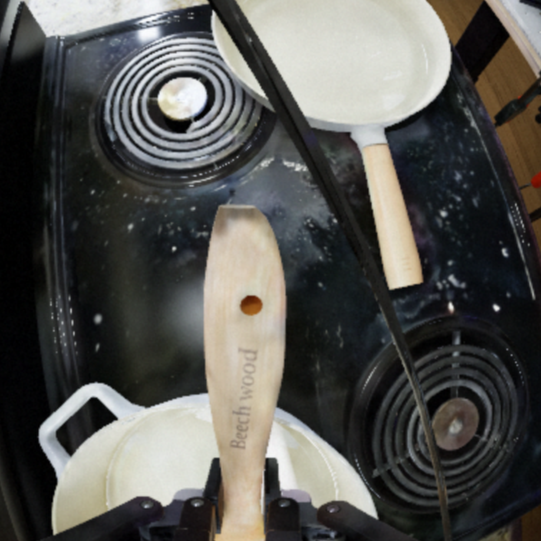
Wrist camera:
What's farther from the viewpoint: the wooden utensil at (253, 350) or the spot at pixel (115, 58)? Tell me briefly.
The spot at pixel (115, 58).
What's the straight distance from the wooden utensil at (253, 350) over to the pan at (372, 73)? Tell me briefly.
Roughly 16.0 in in a straight line.
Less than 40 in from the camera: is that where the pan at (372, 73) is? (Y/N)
Y.
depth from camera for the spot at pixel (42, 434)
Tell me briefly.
Estimated at 9.5 in.
